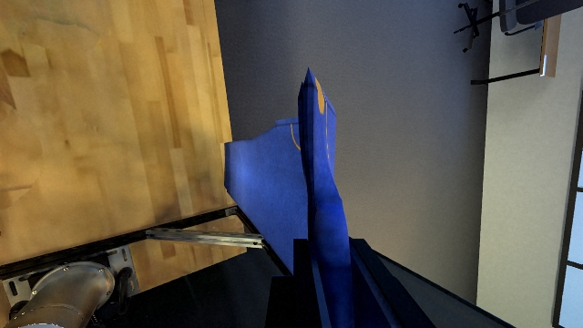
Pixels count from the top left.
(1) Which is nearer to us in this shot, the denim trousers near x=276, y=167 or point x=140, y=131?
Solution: denim trousers near x=276, y=167
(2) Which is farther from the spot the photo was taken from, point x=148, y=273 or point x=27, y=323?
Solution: point x=148, y=273
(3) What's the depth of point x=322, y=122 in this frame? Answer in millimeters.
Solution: 82
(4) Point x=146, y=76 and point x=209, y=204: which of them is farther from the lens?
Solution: point x=209, y=204
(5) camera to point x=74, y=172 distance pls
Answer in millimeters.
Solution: 400
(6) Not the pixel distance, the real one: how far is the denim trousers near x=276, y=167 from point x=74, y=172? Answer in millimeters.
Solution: 468
